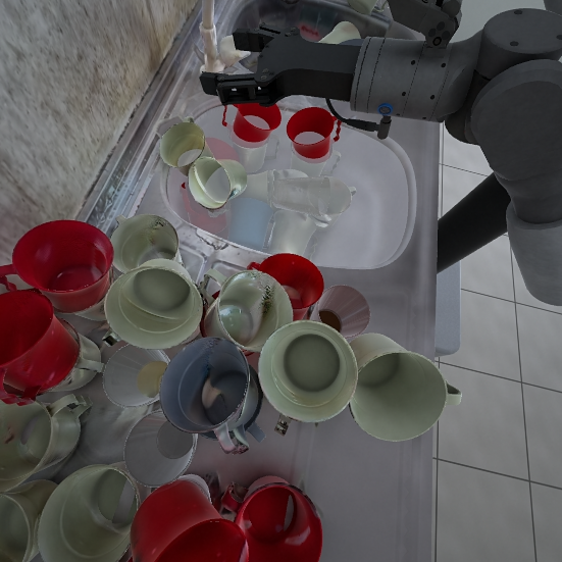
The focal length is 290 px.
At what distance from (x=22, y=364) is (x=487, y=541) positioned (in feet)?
5.390

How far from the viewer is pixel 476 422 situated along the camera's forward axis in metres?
1.300

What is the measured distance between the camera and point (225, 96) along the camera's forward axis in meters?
0.288

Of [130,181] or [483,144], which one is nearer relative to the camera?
[483,144]

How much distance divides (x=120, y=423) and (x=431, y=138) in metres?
0.744

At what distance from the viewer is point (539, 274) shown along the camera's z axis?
15.15 inches

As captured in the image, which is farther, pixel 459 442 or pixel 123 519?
pixel 459 442

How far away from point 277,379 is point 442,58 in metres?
0.312

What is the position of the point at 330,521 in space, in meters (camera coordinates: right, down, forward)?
(0.061, 0.298, 0.362)

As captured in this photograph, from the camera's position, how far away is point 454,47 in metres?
0.237

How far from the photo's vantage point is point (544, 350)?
4.812 ft

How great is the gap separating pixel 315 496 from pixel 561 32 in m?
0.497

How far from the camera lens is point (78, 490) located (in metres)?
0.302

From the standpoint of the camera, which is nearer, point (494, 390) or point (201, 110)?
point (201, 110)

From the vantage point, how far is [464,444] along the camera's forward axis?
1.262 metres

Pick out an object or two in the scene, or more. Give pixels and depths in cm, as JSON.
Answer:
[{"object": "green mug", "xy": [388, 399], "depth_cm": 32.3}, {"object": "red mug", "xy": [261, 512], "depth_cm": 35.4}]

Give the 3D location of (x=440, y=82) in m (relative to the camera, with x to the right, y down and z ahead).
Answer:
(0.127, -0.160, 0.242)

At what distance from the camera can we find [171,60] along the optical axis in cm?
56.5
